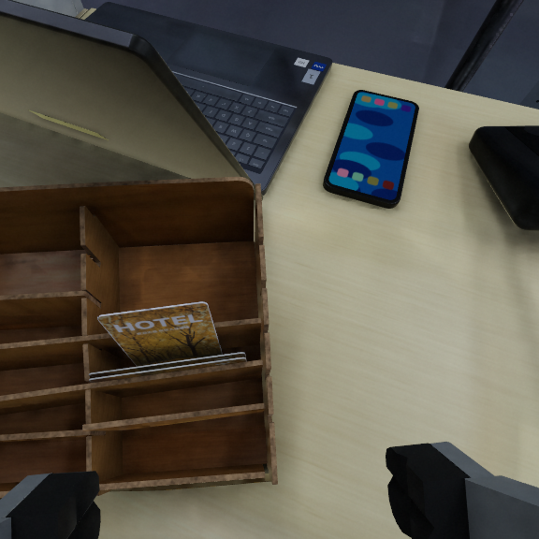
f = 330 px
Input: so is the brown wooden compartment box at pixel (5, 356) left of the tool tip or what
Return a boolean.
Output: true
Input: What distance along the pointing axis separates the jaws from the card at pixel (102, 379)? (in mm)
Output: 102 mm forward.
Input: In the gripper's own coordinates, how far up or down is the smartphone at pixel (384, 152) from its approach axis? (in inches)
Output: Shift 7.7 in up.
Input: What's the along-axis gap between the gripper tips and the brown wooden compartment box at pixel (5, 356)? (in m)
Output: Around 0.117 m to go.
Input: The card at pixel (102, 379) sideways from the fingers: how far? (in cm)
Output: 7.7 cm to the left, more or less.
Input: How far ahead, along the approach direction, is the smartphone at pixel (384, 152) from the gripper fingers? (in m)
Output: Around 0.269 m forward.
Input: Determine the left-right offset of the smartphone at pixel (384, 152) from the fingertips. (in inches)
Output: From here, 6.1 in to the right.
